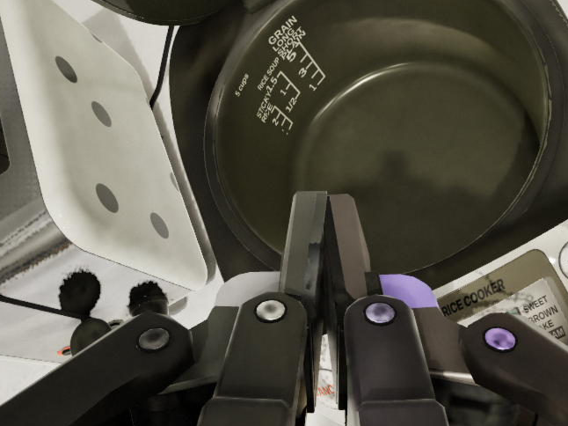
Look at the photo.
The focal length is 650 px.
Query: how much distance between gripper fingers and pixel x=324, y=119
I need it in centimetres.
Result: 35
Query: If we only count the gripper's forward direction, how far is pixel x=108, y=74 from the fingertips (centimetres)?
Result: 39
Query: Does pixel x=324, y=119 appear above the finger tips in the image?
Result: Yes.
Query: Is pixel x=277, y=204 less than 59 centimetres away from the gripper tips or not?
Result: Yes.
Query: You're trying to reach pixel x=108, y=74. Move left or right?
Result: left
